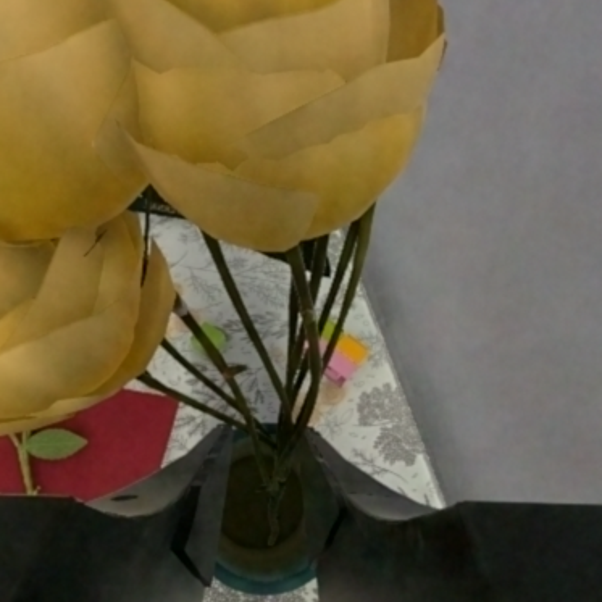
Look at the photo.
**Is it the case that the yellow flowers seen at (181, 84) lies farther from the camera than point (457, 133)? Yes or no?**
no

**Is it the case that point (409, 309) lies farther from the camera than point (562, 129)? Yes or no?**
yes

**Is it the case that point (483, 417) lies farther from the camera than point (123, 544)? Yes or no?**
yes

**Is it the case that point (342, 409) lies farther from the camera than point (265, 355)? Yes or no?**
yes

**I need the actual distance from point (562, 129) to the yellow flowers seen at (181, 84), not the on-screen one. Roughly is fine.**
Around 11in.

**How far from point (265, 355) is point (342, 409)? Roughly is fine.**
I get 12in.

